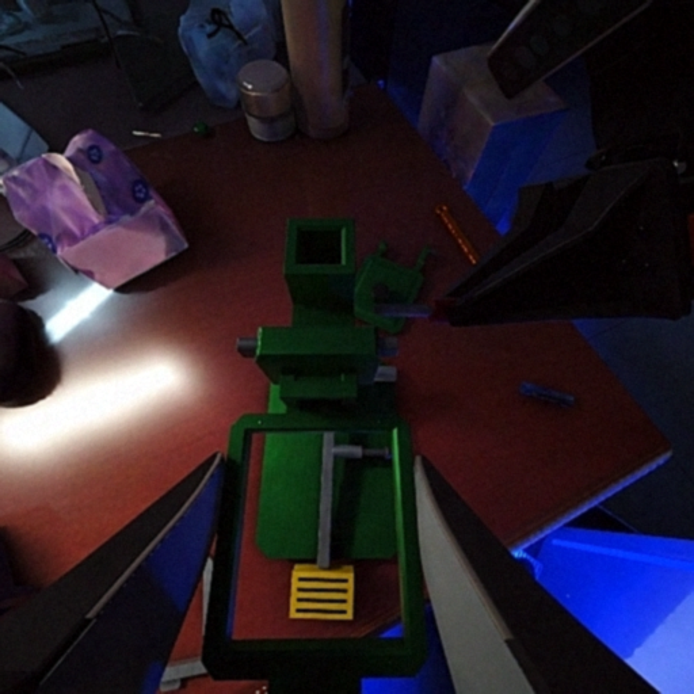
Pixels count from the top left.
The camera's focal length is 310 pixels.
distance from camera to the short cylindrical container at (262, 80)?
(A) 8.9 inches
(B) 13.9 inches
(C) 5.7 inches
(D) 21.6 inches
B
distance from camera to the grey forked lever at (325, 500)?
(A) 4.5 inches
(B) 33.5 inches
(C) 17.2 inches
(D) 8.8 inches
D
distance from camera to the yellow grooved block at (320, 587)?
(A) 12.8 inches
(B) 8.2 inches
B
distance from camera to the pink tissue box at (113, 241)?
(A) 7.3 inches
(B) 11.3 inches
B
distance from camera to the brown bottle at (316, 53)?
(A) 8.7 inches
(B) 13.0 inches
B
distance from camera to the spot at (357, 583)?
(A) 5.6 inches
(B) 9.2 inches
B
